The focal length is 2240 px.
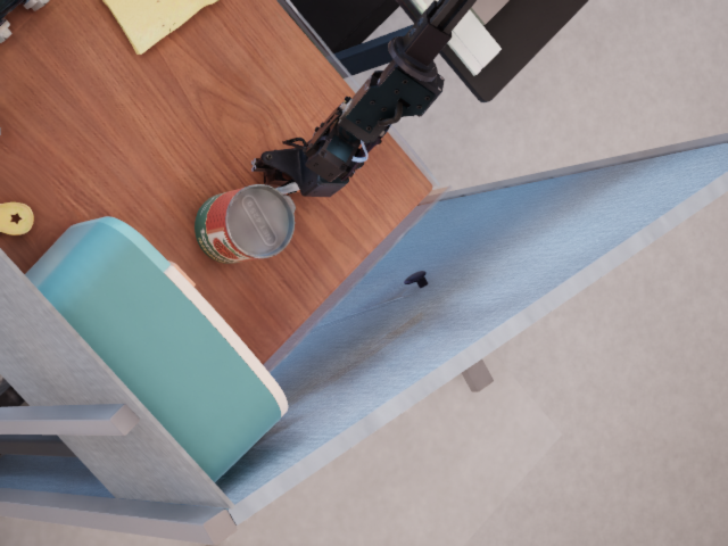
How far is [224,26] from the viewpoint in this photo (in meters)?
2.062

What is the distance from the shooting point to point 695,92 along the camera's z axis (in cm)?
312.6

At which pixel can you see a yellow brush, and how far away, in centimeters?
[16, 229], 196.1 centimeters

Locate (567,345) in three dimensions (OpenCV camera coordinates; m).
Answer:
(0.273, 0.097, 3.015)

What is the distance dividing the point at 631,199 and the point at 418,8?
276 mm

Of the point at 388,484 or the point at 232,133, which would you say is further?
the point at 388,484

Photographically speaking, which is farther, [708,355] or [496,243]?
[708,355]

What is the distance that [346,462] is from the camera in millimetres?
2869

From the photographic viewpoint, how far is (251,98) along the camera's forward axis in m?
2.069

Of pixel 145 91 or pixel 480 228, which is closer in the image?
pixel 145 91

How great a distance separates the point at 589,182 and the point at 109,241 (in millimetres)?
670

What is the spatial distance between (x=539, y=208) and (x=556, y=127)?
0.694 meters

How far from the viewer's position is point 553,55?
3034 mm

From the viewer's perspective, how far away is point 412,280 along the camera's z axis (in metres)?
2.267

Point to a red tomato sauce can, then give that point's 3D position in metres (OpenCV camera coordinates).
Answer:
(220, 230), at (-0.127, -0.038, 1.980)

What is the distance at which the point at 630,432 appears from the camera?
3.048m

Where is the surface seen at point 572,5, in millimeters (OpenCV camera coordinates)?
(207, -266, 2225)

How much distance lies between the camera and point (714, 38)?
3145 millimetres

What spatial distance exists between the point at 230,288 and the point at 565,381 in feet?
3.440
